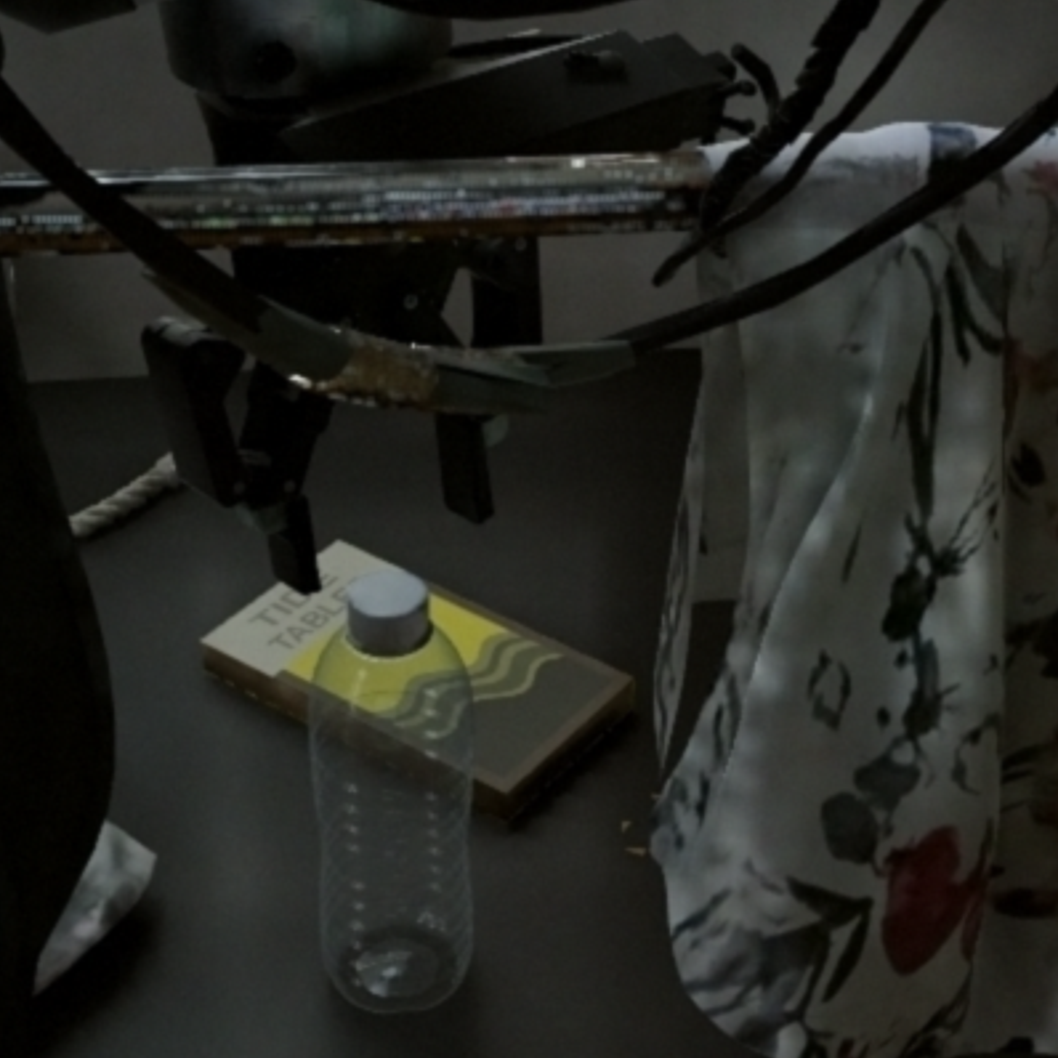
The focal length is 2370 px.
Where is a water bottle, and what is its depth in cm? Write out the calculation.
Location: (368, 774)
Edge pixels: (317, 818), (470, 818)
Size in the image = 470 - 317 = 153 px
Physical size ≈ 5.8 cm
Distance = focal length · physical size / size in the image = 2370 · 5.8 / 153 = 89.8 cm
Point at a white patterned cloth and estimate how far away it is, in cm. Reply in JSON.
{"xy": [1048, 487], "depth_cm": 73.0}
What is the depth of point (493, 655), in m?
1.111
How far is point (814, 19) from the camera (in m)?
1.663
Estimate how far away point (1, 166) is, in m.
1.586
